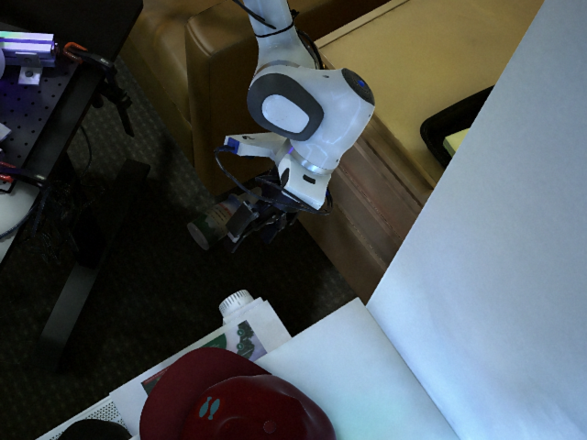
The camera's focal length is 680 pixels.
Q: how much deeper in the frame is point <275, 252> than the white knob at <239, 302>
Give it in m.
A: roughly 0.7 m
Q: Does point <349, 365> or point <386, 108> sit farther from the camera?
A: point <386, 108>
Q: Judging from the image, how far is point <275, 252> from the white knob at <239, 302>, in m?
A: roughly 0.7 m
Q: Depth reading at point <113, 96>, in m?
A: roughly 1.2 m
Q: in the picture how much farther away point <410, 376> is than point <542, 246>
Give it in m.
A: roughly 0.4 m
